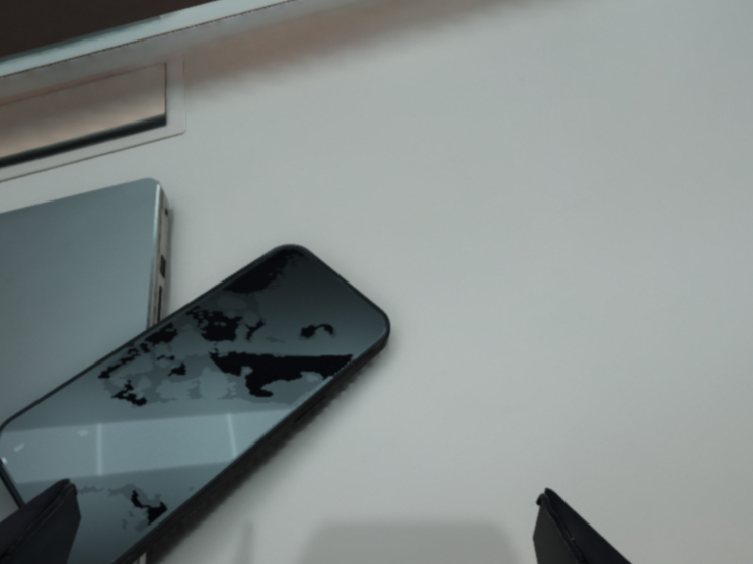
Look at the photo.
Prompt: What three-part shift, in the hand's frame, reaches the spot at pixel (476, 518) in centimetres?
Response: right: 5.5, down: 8.6, forward: 7.7

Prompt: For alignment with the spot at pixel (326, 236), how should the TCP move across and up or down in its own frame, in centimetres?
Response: left: 0.9, down: 1.8

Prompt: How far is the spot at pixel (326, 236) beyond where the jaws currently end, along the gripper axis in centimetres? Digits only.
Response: 21.9

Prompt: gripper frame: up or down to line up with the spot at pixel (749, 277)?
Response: down

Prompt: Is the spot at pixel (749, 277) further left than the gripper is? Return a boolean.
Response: false

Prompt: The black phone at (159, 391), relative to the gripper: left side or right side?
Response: left

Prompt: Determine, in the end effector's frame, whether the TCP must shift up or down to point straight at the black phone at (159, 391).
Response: down

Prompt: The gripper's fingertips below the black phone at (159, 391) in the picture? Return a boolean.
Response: true

